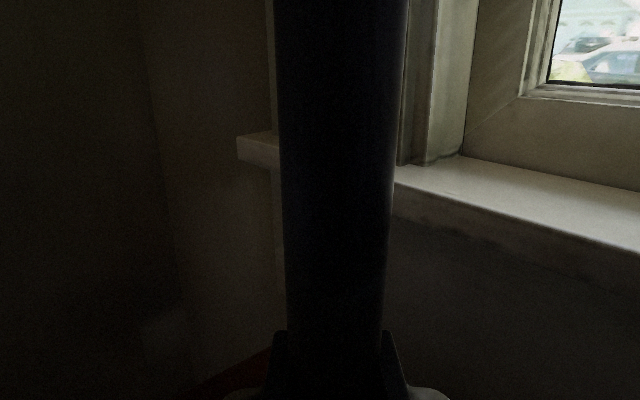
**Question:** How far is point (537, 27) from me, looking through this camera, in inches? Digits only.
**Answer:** 9.7

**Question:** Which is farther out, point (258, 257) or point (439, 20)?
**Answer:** point (258, 257)

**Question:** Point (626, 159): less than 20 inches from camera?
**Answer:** Yes.

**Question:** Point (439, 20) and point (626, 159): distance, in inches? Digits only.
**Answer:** 5.1

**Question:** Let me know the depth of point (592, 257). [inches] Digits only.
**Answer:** 6.8

